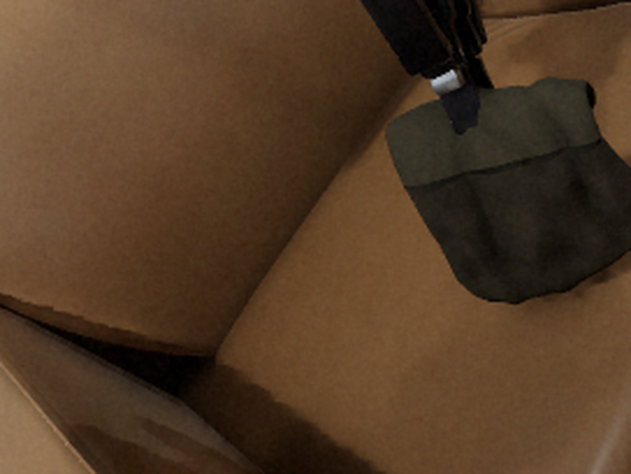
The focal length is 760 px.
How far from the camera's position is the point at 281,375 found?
2.492ft

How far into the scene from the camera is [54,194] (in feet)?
2.681

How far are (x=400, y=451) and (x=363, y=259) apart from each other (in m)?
0.227

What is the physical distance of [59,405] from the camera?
490mm

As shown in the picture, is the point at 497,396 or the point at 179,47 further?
the point at 179,47

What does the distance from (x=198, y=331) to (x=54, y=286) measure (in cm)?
15.0

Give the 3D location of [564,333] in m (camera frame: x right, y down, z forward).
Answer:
(0.179, 0.070, 0.524)

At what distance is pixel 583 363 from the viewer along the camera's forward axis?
0.499 meters

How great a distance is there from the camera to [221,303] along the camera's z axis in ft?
2.894

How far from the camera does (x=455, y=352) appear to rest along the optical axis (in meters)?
0.593

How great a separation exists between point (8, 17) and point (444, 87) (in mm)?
542

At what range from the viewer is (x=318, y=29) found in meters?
0.901

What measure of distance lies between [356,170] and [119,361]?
33.7cm

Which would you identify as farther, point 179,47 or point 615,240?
point 179,47

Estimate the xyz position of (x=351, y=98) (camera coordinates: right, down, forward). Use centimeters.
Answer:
(4.6, -16.6, 91.9)

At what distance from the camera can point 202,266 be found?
2.848ft

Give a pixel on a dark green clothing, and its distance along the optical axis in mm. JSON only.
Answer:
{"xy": [490, 184], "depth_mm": 452}
